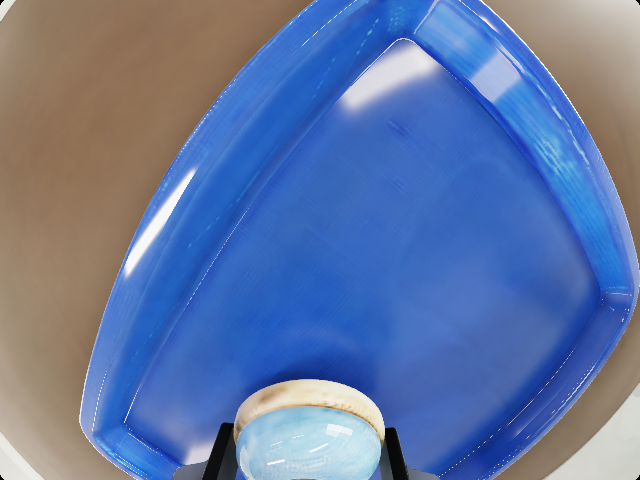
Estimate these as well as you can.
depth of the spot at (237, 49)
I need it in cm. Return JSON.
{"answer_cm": 9.1}
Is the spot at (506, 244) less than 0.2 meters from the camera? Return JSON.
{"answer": true}
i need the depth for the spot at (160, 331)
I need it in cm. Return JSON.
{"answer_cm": 10.7}
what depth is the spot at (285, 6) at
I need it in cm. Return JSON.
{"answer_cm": 8.7}
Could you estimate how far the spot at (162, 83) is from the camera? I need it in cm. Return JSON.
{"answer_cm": 9.2}
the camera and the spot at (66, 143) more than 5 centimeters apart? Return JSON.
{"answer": true}
